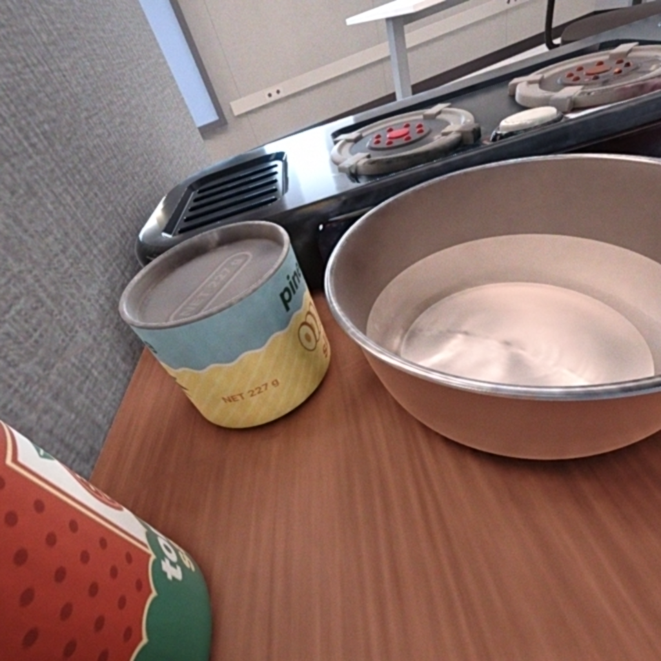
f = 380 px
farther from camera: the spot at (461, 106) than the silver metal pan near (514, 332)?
yes
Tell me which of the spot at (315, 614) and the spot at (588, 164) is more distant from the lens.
the spot at (588, 164)
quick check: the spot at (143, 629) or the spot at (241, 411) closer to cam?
the spot at (143, 629)
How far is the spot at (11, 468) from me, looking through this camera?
65 millimeters
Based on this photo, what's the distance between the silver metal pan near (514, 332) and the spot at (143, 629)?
145 millimeters
